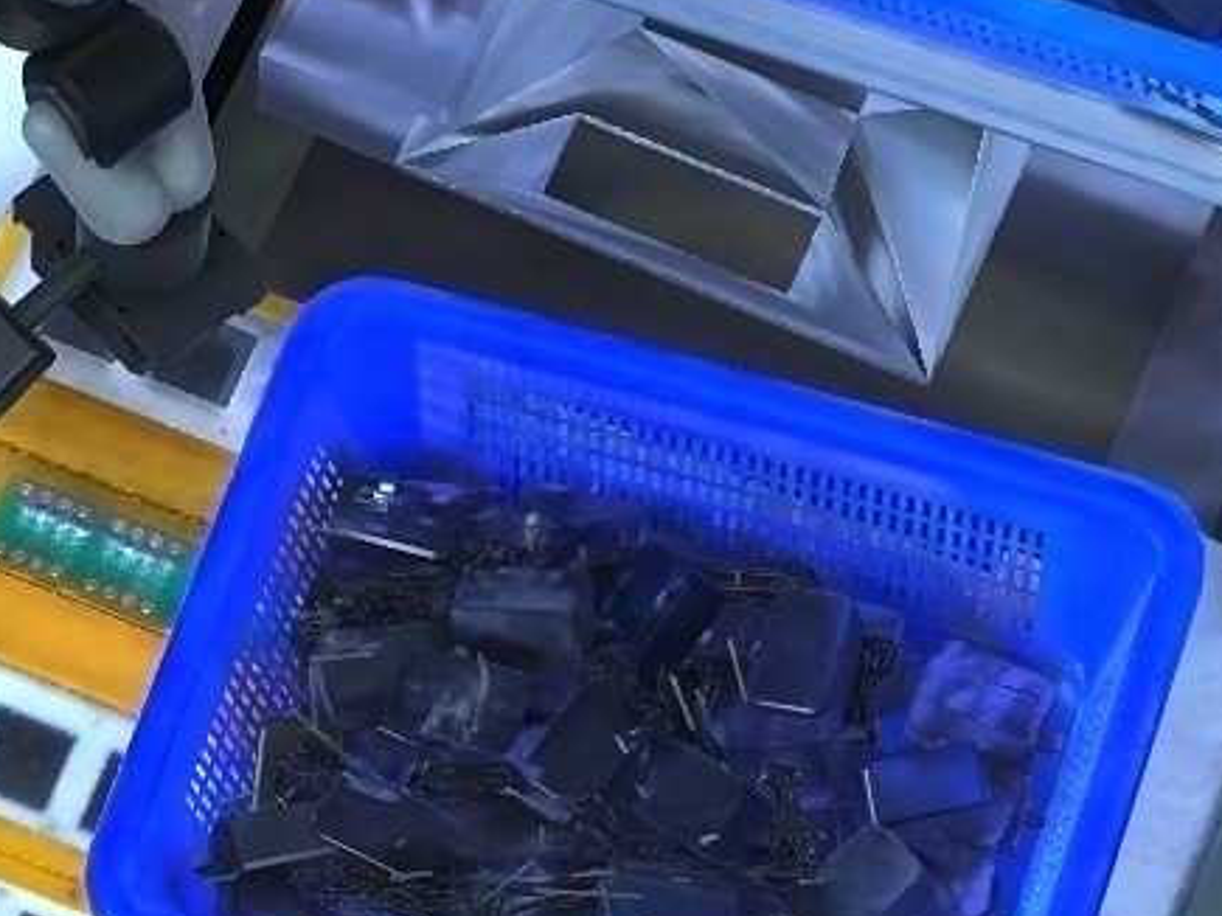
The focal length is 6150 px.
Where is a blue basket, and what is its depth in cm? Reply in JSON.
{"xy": [914, 813], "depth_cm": 270.3}
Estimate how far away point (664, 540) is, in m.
2.788
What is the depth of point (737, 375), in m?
2.725
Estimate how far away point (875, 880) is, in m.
2.675
